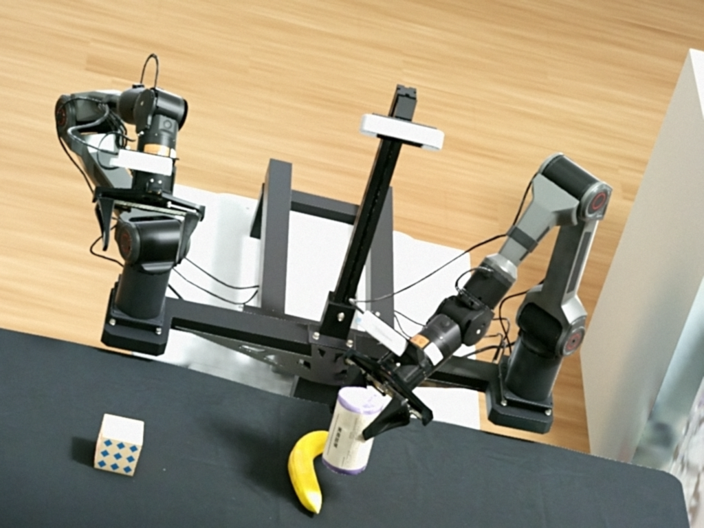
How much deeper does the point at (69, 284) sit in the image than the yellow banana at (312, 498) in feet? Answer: 5.8
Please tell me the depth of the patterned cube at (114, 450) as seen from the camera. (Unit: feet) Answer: 13.0
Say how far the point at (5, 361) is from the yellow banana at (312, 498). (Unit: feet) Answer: 1.7
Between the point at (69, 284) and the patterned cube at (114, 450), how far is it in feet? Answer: 6.0
